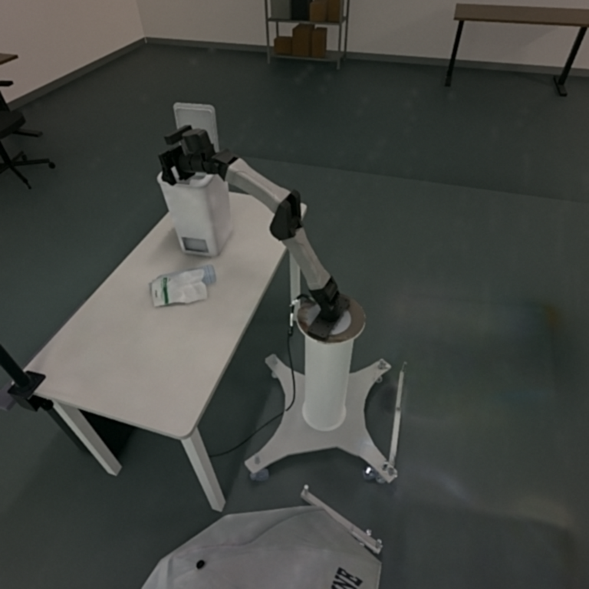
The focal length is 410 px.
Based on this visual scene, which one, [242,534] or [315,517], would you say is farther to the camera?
[315,517]

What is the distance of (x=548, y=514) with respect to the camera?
166.4 cm

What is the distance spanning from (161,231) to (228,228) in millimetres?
310

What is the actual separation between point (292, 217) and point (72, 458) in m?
1.526

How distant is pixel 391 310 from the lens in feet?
8.075

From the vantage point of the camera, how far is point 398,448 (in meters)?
1.868

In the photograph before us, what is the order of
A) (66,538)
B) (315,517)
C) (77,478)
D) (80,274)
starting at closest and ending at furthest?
1. (315,517)
2. (66,538)
3. (77,478)
4. (80,274)

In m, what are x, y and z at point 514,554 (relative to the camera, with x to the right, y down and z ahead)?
(0.835, 0.990, 1.568)

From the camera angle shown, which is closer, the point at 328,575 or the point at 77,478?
the point at 328,575

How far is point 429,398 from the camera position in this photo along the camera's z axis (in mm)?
2044

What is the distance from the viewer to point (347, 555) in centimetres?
119.3

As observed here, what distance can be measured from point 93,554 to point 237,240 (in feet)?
4.432

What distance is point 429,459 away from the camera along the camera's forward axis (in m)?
1.831

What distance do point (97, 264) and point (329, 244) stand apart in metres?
1.601

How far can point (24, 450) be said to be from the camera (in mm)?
1886

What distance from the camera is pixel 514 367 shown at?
216.4 cm

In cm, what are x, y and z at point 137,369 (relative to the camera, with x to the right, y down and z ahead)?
(-49.0, 23.3, 128.7)

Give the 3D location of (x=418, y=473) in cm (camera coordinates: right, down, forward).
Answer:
(53.7, 77.6, 178.7)

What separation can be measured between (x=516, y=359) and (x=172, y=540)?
1.870 metres

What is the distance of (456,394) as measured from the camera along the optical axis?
2.057 metres

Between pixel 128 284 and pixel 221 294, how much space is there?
36.5cm

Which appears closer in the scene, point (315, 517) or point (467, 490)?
point (315, 517)

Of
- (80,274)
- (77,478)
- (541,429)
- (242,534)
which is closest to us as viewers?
(242,534)
